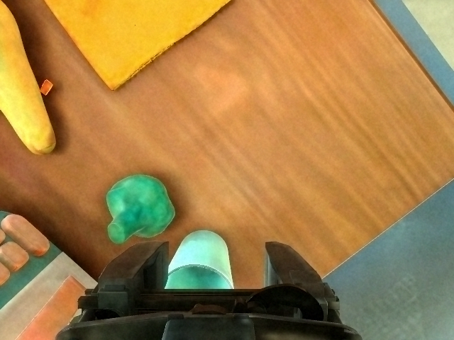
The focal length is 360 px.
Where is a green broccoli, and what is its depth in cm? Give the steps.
Pixel: (135, 194)
Edges: (131, 175), (144, 237)
Apparent size = sqrt((144 - 131)^2 + (237 - 175)^2) = 63 px
Actual size: about 4.7 cm
Depth = focal length * actual size / apparent size = 360 * 4.7 / 63 = 26.9 cm
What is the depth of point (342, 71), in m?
0.258
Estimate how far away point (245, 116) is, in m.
0.266
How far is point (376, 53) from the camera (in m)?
0.255
